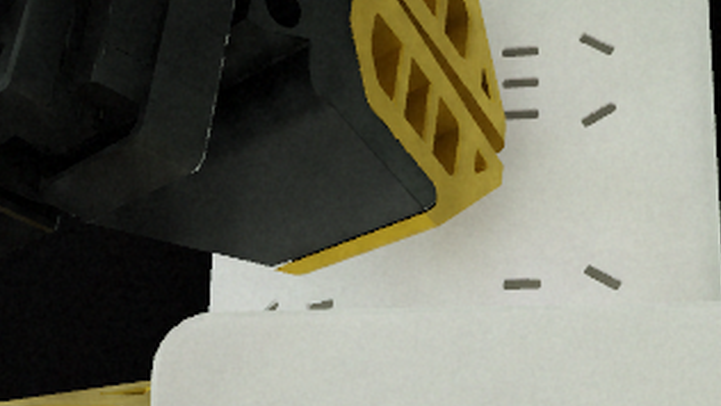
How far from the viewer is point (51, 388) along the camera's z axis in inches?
12.58

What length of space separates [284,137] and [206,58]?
0.097ft

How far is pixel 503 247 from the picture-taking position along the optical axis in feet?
0.777

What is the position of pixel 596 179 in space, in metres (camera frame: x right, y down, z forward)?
(0.042, -0.004, 0.238)

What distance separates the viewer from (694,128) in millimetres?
238

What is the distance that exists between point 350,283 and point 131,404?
0.111m

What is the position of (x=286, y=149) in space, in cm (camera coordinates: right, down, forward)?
(-1.0, -0.7, 18.7)

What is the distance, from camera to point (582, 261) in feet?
0.765

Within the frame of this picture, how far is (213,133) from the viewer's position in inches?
7.42

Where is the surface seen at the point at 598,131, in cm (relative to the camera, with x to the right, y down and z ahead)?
(4.3, -1.3, 24.1)

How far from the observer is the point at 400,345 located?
0.126 meters

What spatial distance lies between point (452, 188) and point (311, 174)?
2.8cm

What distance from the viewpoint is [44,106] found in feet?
0.487

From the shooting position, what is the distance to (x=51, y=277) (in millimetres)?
330

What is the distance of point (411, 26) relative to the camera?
202 mm
